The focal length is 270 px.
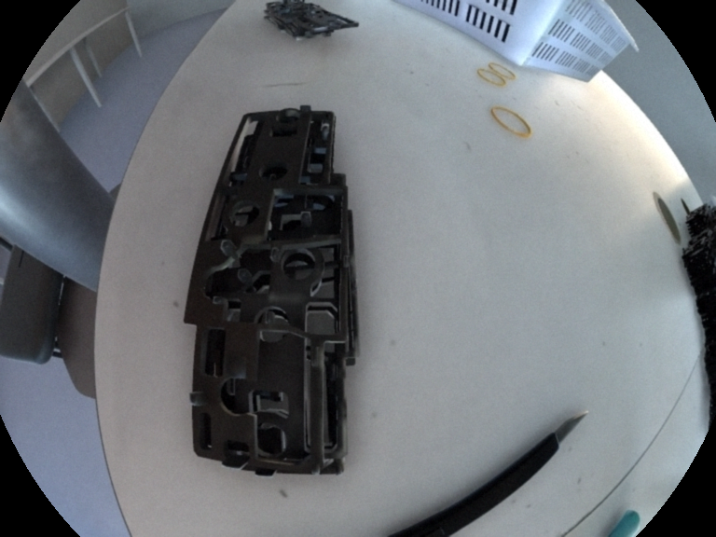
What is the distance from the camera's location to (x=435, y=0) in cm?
21.3

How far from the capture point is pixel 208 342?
0.204 feet

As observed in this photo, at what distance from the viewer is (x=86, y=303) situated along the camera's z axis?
1.272 feet

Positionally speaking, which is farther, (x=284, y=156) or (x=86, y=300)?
(x=86, y=300)

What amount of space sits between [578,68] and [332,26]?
1.278 ft

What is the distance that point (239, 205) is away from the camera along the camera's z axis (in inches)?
2.98

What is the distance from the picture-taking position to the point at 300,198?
0.09 metres

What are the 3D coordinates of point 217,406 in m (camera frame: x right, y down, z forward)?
(-0.034, 0.034, 0.053)

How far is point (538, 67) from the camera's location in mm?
210

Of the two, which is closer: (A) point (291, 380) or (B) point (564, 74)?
(A) point (291, 380)

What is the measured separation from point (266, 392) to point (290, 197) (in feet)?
0.22

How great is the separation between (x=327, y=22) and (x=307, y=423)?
0.790ft

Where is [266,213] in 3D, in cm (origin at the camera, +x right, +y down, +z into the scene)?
(-2.7, -1.6, 7.4)

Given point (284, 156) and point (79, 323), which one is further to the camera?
point (79, 323)

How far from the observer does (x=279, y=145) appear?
0.09 m

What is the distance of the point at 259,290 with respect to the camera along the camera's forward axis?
0.270 ft

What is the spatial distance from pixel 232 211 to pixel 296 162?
2.7 cm
